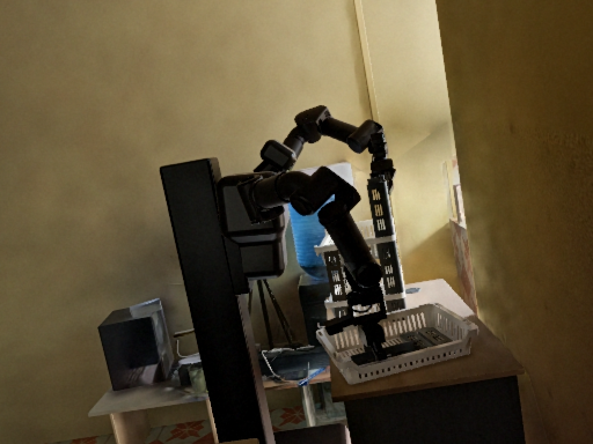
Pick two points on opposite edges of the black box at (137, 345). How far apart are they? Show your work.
Real size ≈ 33.5 cm
Endpoints: (104, 353), (168, 339)
Size in pixels = √((168 − 104)² + (353 − 339)²) = 66 px
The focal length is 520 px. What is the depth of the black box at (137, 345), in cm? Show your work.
Depth = focal length × real size ÷ size in pixels = 520 × 33.5 ÷ 66 = 263.9 cm
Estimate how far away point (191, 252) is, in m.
1.77
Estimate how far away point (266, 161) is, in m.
1.71
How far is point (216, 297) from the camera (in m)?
1.79
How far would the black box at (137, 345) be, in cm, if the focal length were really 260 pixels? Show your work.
Depth = focal length × real size ÷ size in pixels = 260 × 33.5 ÷ 66 = 132.0 cm
